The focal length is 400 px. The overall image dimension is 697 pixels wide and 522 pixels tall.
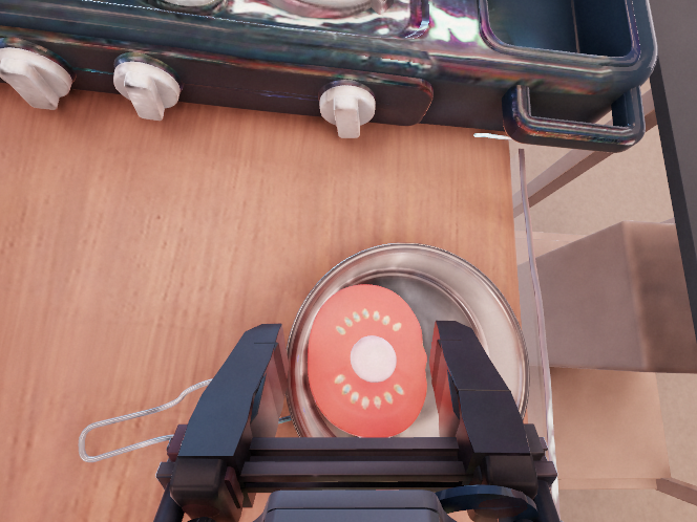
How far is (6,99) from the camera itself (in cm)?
19.7

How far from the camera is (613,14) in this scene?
0.198 metres

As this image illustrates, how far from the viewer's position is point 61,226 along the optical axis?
0.610 ft

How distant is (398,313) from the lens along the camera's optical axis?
0.165 meters

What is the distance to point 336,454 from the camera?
10.6 cm

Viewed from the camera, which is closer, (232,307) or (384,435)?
(384,435)

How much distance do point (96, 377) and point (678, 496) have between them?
0.922 metres

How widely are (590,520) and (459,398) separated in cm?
104.4

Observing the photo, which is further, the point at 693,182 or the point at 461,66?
the point at 693,182

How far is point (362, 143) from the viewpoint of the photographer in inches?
8.27

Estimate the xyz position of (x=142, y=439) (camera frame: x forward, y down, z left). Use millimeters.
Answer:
(170, 74, 85)

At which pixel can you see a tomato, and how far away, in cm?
[385,376], 15.1 cm

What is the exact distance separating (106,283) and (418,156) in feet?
0.535

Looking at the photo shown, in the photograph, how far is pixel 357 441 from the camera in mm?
105

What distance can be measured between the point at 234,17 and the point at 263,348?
0.473ft

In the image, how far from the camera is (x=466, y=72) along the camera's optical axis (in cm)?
17.6

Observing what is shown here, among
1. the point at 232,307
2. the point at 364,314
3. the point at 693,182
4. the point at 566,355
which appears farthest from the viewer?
the point at 566,355

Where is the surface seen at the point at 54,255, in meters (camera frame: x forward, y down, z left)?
(0.183, -0.003, 0.132)
